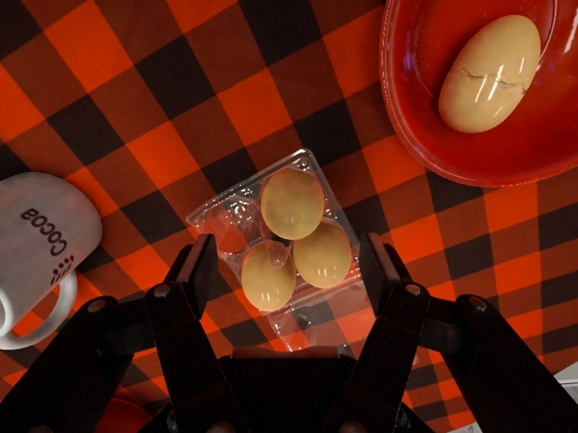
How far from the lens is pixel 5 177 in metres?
0.232

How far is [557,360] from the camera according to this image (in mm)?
343

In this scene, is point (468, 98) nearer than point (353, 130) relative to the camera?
Yes

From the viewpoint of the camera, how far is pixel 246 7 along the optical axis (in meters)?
0.180

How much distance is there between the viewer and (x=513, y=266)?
0.276m

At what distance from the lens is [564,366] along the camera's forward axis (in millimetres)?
348

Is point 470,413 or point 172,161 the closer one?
point 172,161

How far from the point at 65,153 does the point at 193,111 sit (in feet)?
0.355

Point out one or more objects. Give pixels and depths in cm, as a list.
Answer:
- white mug (65, 233): 21.0 cm
- cracked toy egg (509, 39): 15.4 cm

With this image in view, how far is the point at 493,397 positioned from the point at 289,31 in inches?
8.18

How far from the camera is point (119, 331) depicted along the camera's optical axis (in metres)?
0.095

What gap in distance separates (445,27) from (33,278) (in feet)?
1.006

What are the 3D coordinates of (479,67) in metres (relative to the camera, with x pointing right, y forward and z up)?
(0.107, 0.162, 0.084)

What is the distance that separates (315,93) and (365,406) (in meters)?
0.191

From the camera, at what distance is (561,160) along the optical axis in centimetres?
17.3

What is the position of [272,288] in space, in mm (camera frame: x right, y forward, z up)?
(-12, 207, -52)

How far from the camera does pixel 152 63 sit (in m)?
0.194

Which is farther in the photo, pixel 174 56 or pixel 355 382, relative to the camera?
pixel 174 56
